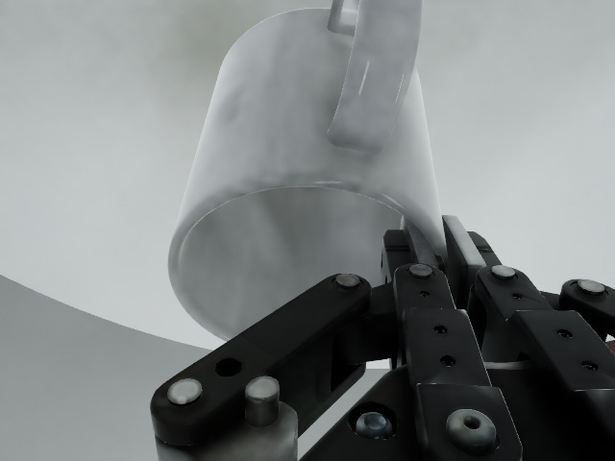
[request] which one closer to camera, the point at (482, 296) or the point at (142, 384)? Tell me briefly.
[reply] The point at (482, 296) is nearer.
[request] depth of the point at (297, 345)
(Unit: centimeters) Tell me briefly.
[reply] It's roughly 10.0 centimeters from the lens.
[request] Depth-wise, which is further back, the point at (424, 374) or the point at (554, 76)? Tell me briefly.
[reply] The point at (554, 76) sits farther back.
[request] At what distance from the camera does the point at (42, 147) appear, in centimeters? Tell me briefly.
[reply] Maybe 36.0 centimeters.
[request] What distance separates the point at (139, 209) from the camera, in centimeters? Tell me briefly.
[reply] The camera is 40.1 centimeters from the point at (139, 209).
